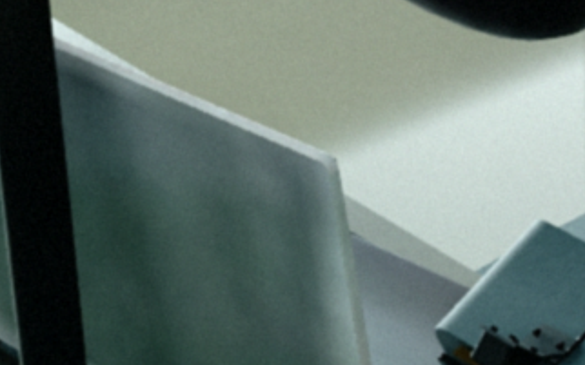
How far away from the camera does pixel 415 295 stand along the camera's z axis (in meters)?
1.567

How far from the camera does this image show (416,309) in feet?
5.088

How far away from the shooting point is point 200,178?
128.0 centimetres

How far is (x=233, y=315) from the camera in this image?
1.318 m

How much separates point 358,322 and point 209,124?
122mm

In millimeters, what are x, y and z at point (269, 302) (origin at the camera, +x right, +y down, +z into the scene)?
(-11, 61, 1284)

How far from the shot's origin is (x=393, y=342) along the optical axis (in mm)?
1518

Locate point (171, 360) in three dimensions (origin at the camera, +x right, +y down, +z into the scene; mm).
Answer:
(-66, 98, 1393)

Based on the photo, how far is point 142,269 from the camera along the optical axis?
137.0 centimetres

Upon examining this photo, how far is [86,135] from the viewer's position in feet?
4.426

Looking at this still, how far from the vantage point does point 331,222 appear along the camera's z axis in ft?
3.956

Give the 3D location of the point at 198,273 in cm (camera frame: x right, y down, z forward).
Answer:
(-4.9, 4.7, 132.6)

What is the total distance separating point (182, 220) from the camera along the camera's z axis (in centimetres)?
131.3
